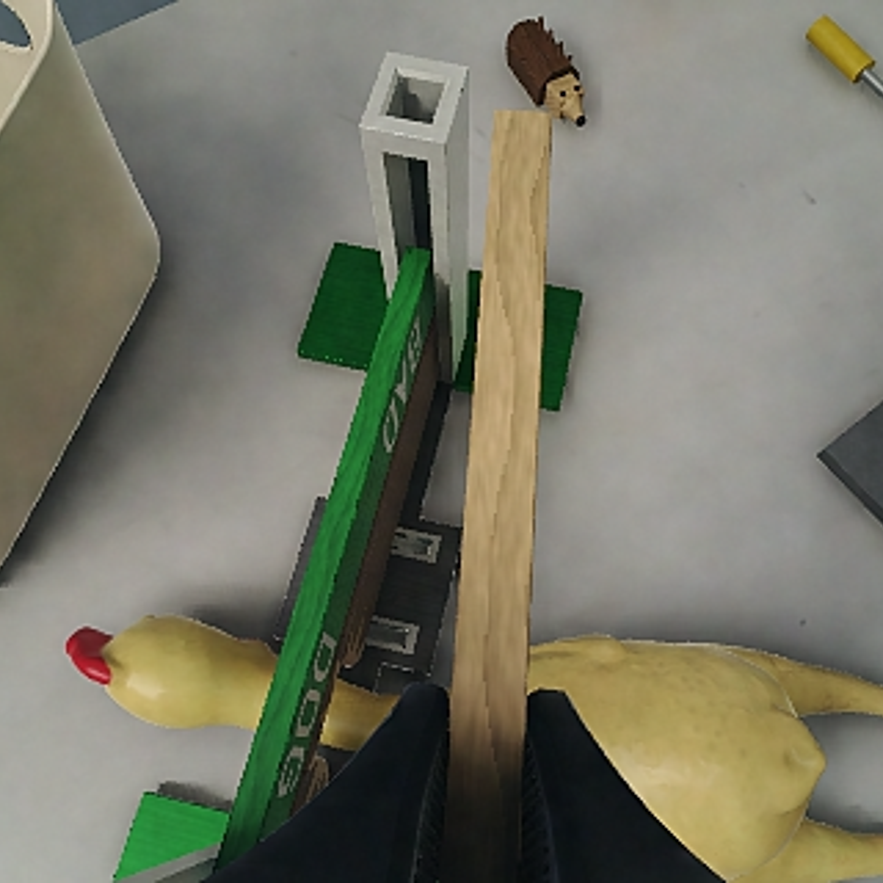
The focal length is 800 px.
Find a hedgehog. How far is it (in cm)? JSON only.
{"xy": [522, 48], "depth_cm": 44.6}
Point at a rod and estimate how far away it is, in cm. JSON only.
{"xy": [856, 70], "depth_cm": 45.4}
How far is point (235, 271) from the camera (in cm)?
41.1
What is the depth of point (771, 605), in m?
0.354
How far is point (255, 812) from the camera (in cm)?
22.3
